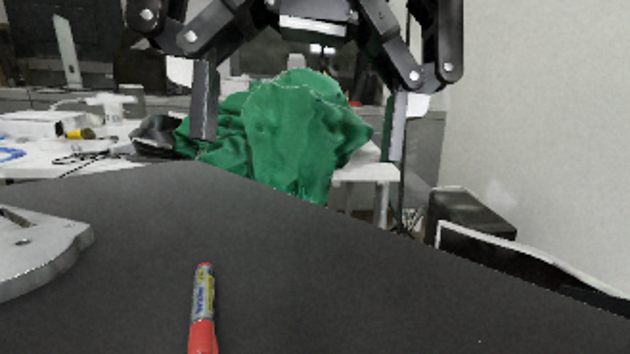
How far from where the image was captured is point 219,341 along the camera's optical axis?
28.3cm

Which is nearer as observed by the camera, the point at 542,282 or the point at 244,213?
the point at 244,213

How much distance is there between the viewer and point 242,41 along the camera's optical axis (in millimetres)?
184

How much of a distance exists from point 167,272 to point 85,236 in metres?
0.128

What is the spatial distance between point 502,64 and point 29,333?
1.654 metres

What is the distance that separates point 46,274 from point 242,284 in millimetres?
184

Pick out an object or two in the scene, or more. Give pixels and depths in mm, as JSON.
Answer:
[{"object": "marker", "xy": [205, 274], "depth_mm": 347}]

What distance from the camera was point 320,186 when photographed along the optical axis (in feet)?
2.766

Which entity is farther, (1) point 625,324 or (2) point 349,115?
(2) point 349,115

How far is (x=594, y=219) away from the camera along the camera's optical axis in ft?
2.906

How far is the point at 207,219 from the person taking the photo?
0.521 metres

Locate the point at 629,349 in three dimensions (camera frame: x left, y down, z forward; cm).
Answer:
(-26.9, 14.8, 24.2)

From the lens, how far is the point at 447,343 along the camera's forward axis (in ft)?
0.864

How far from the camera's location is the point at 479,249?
90.5cm

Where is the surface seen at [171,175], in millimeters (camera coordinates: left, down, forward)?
(272, 0, 733)

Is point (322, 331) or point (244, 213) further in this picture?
point (244, 213)

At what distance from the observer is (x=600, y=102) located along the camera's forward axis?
2.909 ft

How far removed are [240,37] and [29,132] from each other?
1219 mm
